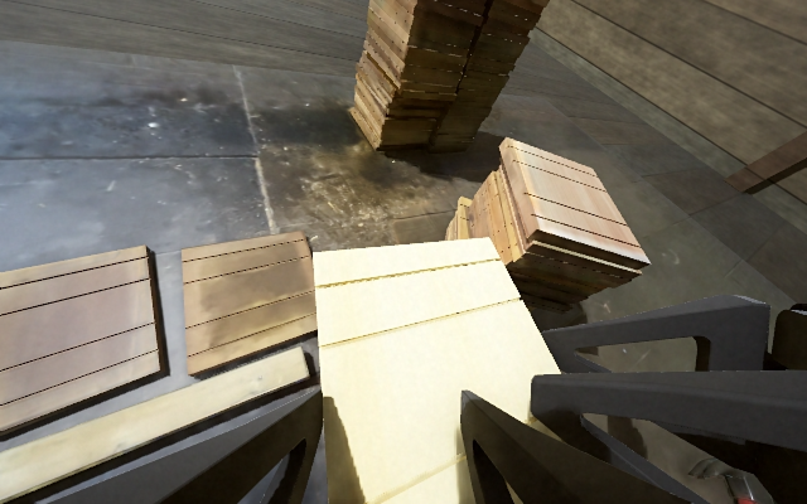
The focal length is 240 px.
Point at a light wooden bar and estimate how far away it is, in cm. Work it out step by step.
Position in the image: (146, 423)
Opposite edges: (142, 402), (157, 439)
Size in pixels = sqrt((157 - 142)^2 + (439 - 402)^2) = 40 px
Physical size: about 3.1 cm
Depth = focal length * physical size / size in pixels = 240 * 3.1 / 40 = 18.6 cm
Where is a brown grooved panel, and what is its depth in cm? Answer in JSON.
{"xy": [250, 297], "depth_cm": 25.6}
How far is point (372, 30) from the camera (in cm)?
39.7
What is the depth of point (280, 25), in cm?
67.9
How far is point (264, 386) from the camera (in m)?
0.213
